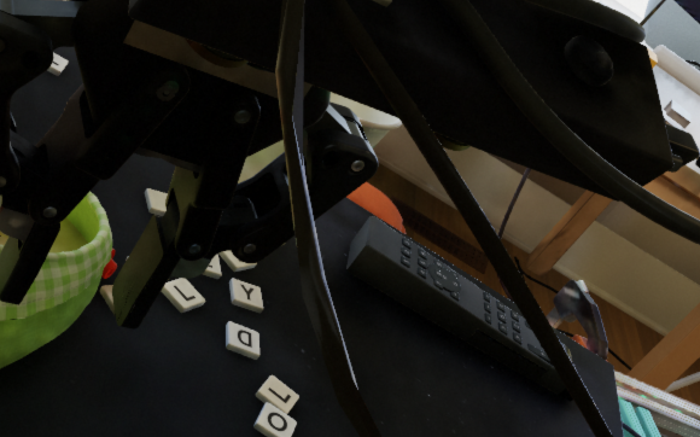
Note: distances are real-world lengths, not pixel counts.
Euclidean distance the point at (162, 392) to the point at (530, 370): 28.6 cm
the point at (162, 392) depth from viewpoint: 49.4 cm
farther object (the point at (285, 65) | the point at (198, 332)): The point at (198, 332)
